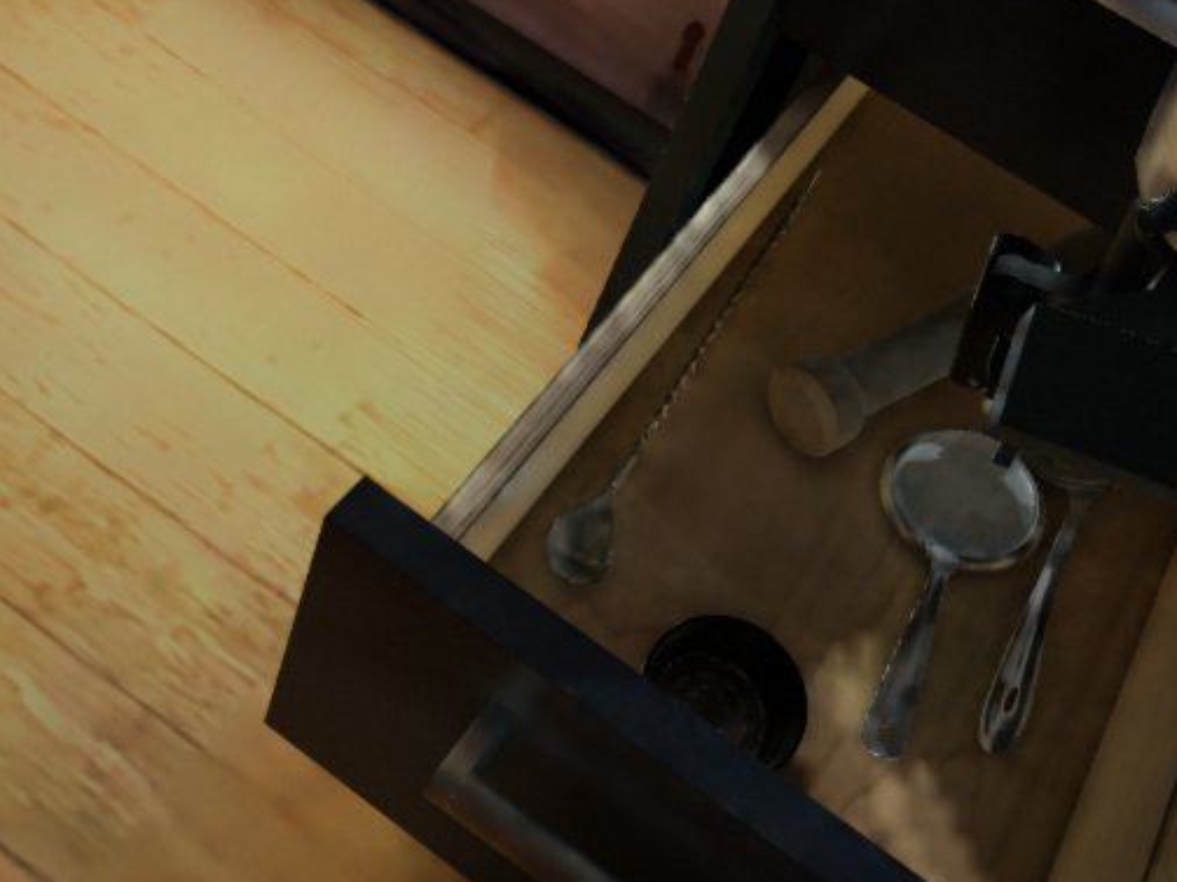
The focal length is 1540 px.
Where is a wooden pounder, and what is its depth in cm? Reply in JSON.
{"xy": [888, 368], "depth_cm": 67.7}
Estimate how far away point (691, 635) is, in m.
0.591
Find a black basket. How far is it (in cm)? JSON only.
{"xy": [735, 642], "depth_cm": 59.5}
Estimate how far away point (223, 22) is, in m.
1.636
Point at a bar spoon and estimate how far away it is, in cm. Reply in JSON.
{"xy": [572, 536], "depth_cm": 61.7}
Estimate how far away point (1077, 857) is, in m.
0.565
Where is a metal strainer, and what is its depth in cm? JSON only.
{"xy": [974, 522], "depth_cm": 64.7}
